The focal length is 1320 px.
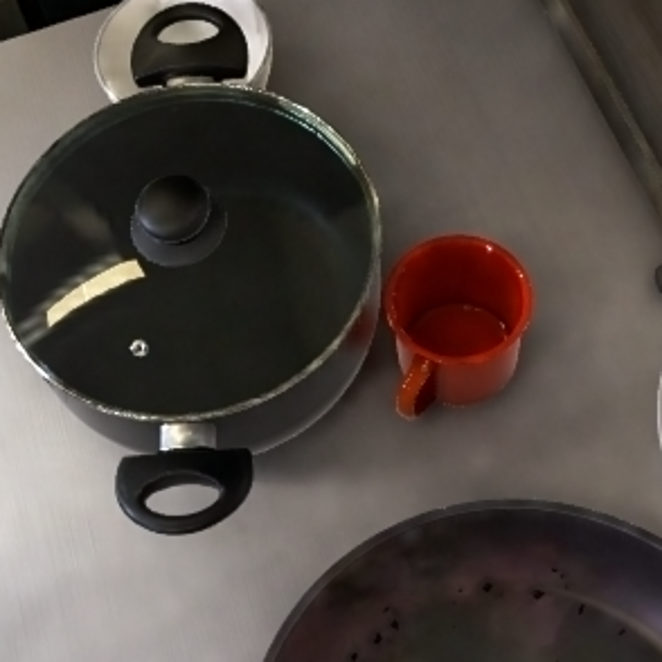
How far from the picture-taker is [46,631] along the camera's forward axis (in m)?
0.83

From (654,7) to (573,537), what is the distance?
1.429ft

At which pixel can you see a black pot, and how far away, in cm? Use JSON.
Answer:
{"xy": [190, 460], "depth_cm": 76.1}

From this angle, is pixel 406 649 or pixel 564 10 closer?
pixel 406 649

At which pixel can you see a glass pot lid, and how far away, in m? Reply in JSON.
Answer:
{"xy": [167, 212], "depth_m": 0.782}

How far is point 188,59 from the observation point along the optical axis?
2.943 feet

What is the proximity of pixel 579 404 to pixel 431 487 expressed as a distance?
11.3 centimetres

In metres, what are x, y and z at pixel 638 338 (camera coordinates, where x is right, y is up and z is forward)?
(0.204, -0.005, 0.892)

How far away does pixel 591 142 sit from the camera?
0.96 metres

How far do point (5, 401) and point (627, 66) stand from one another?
515 mm

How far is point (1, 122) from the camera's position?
3.351ft

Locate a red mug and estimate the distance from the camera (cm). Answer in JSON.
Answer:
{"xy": [469, 302], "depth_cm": 90.9}

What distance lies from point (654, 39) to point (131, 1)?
0.39 m

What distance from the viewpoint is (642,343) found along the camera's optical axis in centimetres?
89.0

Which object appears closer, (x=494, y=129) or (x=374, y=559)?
(x=374, y=559)

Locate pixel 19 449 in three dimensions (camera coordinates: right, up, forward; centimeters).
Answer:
(-21.3, -8.1, 89.3)

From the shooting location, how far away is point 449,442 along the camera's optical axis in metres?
0.87

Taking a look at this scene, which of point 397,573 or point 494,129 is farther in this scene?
point 494,129

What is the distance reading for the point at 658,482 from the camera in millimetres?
846

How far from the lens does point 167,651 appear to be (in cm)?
82.2
